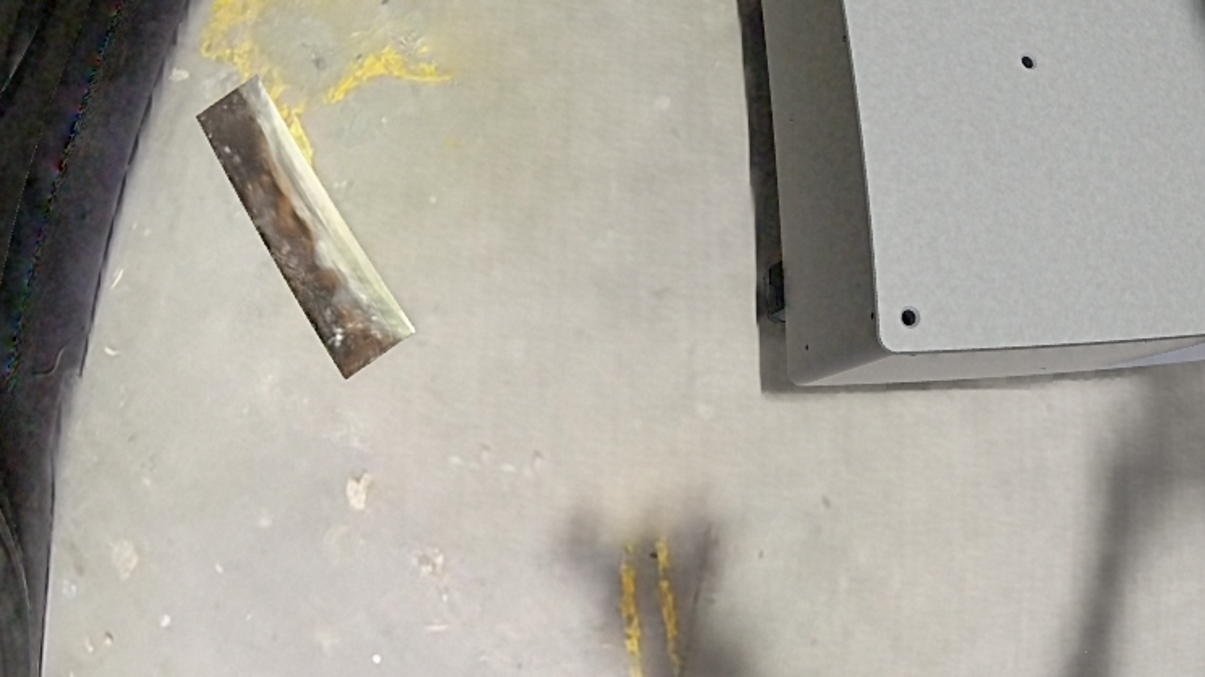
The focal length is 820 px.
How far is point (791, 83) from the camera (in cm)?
60.5
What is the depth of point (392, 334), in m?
0.82
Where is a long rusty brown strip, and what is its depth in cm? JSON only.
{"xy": [251, 144], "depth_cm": 87.5}
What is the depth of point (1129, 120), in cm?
46.0
